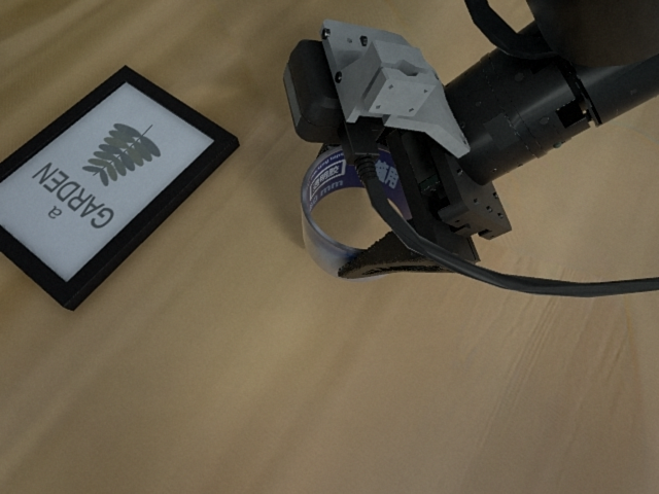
**Question:** Give an estimate of the distance between pixel 415,206 and pixel 452,216. Answer in inches. Return JSON.
**Answer:** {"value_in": 0.7}

**Question:** what is distance of pixel 452,216 to the camera
Answer in inches. Return JSON.
**Answer:** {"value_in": 7.0}

**Question:** What is the direct line distance between pixel 569,43 and pixel 81,174 in inches? Return JSON.
**Answer:** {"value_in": 14.8}

**Question:** depth of pixel 569,43
Answer in inches. Return JSON.
**Answer:** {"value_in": 5.0}

**Question:** In this picture, how far from the camera is pixel 636,2 in inches? Return JSON.
**Answer:** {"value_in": 3.9}

**Question:** Could you estimate how far pixel 81,174 is from the camera in inches? Return JSON.
**Answer:** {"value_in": 13.7}

